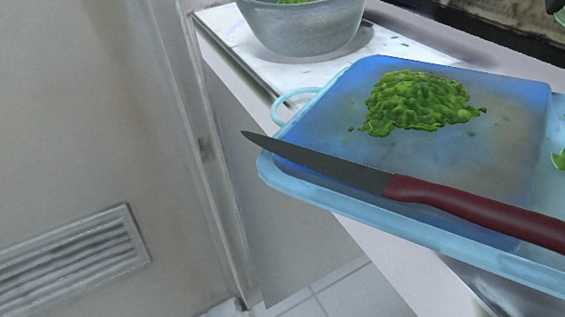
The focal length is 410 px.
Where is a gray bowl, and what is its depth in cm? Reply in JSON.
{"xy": [331, 25], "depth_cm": 43.2}
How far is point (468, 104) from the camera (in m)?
0.305
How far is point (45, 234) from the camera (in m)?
0.762
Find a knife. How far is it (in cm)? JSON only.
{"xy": [557, 230], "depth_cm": 19.5}
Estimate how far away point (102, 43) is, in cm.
66.7
